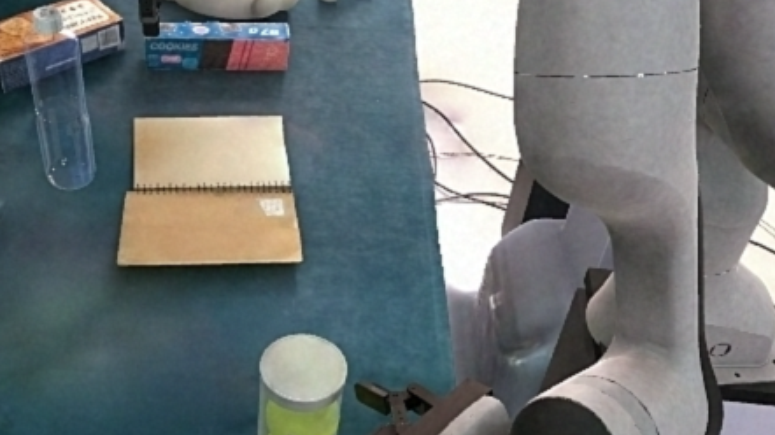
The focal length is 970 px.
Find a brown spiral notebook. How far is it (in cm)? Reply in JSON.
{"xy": [214, 186], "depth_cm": 125.3}
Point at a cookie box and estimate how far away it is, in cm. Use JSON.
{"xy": [190, 53], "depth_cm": 142.4}
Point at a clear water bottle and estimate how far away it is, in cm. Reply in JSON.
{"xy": [69, 155], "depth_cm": 119.3}
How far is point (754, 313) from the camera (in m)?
1.043
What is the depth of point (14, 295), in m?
1.110
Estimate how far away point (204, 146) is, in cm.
130.9
